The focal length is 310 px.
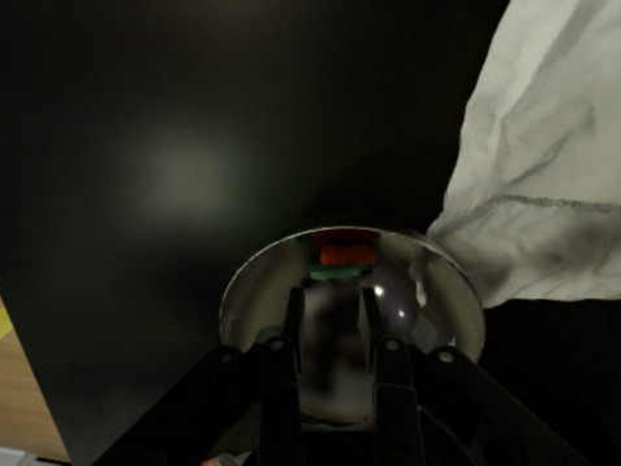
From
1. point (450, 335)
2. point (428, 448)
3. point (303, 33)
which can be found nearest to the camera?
point (303, 33)

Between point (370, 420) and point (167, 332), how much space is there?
0.16 meters

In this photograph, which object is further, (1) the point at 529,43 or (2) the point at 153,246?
(2) the point at 153,246

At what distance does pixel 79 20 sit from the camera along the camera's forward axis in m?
0.15

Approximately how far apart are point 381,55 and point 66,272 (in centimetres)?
24.7

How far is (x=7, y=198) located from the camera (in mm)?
202

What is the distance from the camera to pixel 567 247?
0.17 metres

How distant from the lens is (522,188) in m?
0.15

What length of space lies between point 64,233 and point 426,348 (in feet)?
0.79

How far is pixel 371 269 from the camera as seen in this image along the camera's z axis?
193 millimetres

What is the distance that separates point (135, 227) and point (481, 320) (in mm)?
202

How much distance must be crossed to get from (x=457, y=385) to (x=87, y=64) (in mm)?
217

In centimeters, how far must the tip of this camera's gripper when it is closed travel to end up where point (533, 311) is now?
13.8

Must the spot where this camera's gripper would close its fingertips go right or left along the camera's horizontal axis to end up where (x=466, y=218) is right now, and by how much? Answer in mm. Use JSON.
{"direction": "right", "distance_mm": 65}

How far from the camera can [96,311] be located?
0.24m

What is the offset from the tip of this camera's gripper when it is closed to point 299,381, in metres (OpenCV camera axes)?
(-0.018, 0.052, 0.022)

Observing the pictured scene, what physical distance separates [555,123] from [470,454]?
0.14 m

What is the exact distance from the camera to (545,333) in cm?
20.2

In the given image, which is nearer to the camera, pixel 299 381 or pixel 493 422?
pixel 493 422

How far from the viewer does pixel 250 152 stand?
0.17 m

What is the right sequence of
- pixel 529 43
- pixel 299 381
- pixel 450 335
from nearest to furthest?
1. pixel 529 43
2. pixel 450 335
3. pixel 299 381

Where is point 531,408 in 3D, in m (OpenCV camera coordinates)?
(0.174, 0.138, 0.237)

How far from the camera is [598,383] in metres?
0.22

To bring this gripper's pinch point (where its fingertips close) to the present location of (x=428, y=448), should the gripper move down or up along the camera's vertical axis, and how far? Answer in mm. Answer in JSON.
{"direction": "down", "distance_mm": 151}

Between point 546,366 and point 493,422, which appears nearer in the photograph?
point 493,422

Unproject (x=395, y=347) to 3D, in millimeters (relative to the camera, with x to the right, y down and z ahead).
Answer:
(32, 43, 115)

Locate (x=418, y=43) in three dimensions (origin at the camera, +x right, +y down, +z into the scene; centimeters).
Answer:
(4.9, -8.5, 13.7)
